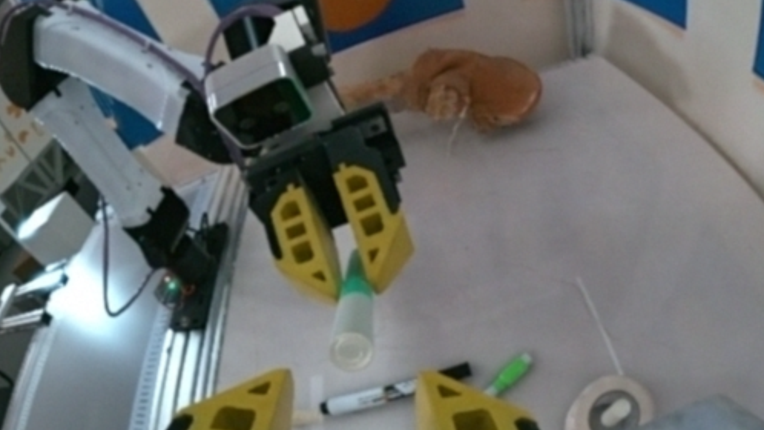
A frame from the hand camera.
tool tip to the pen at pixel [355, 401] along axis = 9.8 cm
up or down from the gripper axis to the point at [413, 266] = down
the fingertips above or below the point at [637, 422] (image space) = above
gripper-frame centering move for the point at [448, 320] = right by 9.2 cm / down by 18.3 cm
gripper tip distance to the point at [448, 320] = 26.6 cm
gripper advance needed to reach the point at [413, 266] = 24.8 cm
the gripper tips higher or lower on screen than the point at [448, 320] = lower
